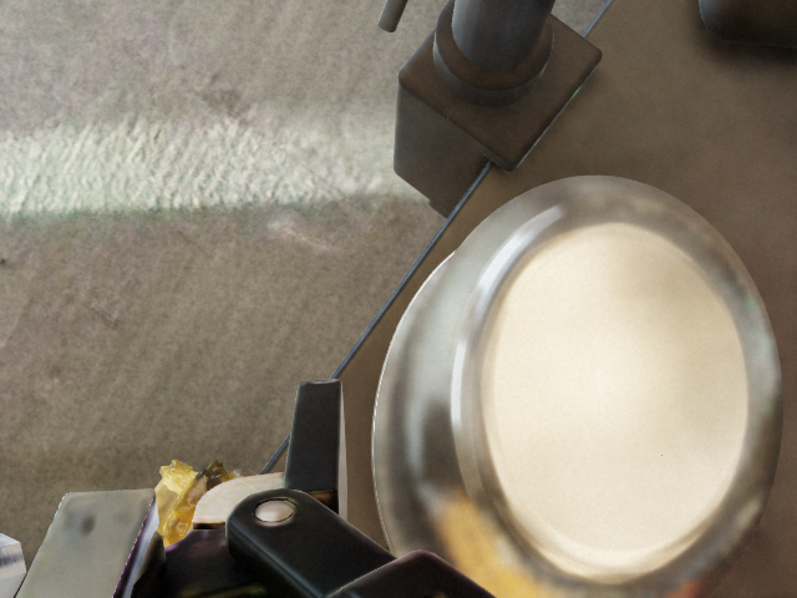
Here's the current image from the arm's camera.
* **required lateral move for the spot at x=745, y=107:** right
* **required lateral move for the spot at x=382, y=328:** left
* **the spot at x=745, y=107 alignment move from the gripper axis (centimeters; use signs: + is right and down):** [5.2, -4.3]
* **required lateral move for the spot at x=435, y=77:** left
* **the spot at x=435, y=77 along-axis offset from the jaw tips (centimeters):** 5.6
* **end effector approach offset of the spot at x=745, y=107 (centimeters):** 6.0
